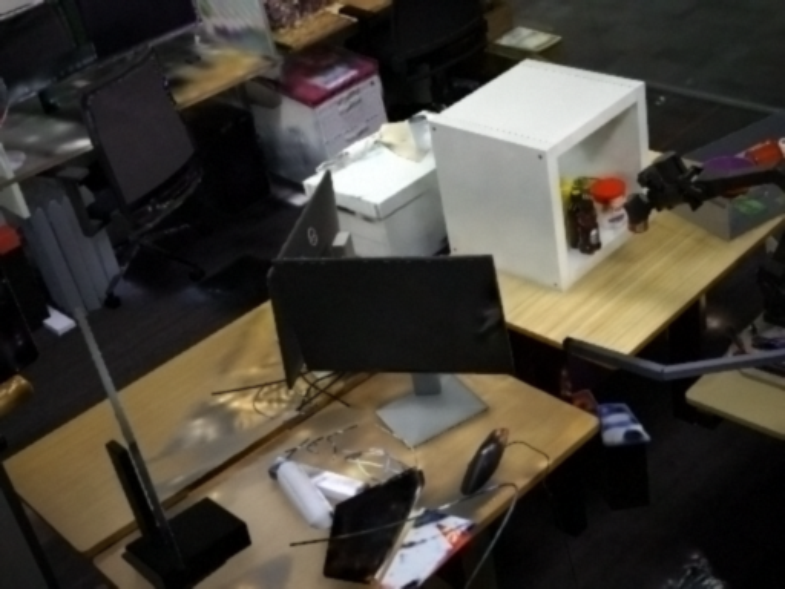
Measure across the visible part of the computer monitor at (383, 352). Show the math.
Actual size ≈ 52.1 cm
Opposite edges: (302, 354), (510, 350)
Apparent size = √((510 - 302)² + (354 - 350)²) = 208 px
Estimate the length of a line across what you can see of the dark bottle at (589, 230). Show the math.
Actual size ≈ 11.6 cm
Opposite edges: (589, 211), (589, 254)
Apparent size = 254 - 211 = 43 px
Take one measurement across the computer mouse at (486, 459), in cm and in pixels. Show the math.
Actual size ≈ 19.2 cm
Opposite edges: (463, 495), (507, 428)
Apparent size = √((507 - 463)² + (495 - 428)²) = 80 px
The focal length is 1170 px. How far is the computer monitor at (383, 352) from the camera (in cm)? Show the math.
Distance from the camera = focal length · actual size / apparent size = 1170 · 52.1 / 208 = 293.1 cm
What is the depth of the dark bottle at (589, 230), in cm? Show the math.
Distance from the camera = focal length · actual size / apparent size = 1170 · 11.6 / 43 = 315.6 cm
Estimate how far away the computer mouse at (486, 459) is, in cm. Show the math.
Distance from the camera = focal length · actual size / apparent size = 1170 · 19.2 / 80 = 280.8 cm
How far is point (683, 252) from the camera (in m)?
3.081
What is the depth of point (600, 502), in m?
3.577
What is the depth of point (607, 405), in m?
3.429
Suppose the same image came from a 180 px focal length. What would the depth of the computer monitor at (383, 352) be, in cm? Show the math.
Distance from the camera = focal length · actual size / apparent size = 180 · 52.1 / 208 = 45.1 cm
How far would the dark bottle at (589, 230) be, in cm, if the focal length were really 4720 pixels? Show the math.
Distance from the camera = focal length · actual size / apparent size = 4720 · 11.6 / 43 = 1273.3 cm
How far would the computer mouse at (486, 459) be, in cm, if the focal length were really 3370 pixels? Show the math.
Distance from the camera = focal length · actual size / apparent size = 3370 · 19.2 / 80 = 808.8 cm
